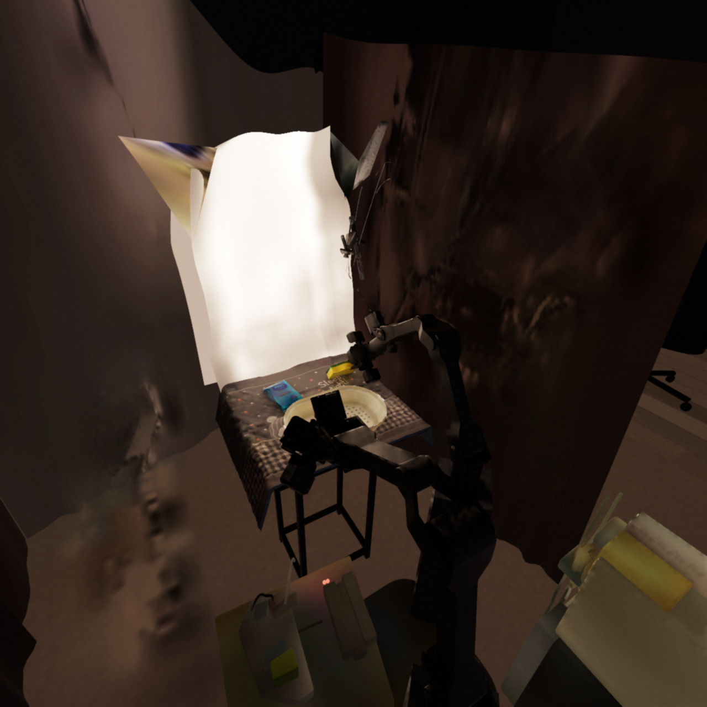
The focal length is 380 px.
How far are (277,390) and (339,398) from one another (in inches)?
22.60

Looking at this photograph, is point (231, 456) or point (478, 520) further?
point (231, 456)

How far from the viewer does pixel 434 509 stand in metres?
0.973

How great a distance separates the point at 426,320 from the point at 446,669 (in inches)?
27.79

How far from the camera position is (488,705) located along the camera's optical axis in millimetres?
531

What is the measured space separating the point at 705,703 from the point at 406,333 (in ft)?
2.734

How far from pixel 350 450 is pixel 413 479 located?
16.1cm

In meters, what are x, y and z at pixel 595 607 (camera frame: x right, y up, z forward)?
(0.398, -0.417, 0.626)

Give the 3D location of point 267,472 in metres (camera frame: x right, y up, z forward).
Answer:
(-0.223, -0.309, 0.989)

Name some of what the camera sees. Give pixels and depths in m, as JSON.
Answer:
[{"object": "blue package", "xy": [283, 394], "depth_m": 1.226}]

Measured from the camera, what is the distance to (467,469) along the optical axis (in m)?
0.911

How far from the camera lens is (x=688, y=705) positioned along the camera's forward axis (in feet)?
1.745

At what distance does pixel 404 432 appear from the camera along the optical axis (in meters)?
1.137

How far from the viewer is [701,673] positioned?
1.664ft

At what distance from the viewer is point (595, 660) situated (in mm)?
654

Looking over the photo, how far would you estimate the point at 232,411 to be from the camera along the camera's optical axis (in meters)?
1.212

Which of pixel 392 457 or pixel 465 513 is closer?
pixel 465 513

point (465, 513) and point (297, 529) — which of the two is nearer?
point (465, 513)
